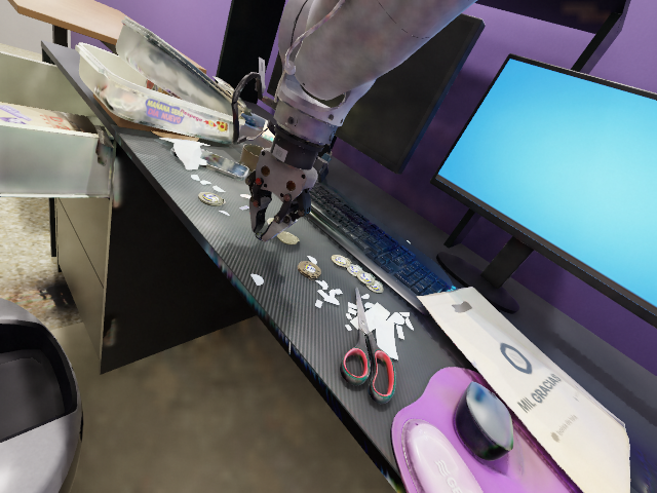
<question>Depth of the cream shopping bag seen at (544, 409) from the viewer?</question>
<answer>378 millimeters</answer>
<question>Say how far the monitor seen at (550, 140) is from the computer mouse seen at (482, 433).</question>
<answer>557 millimeters</answer>
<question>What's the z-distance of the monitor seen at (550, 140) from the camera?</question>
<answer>577 millimeters</answer>
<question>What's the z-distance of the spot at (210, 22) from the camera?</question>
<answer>1638 millimeters</answer>
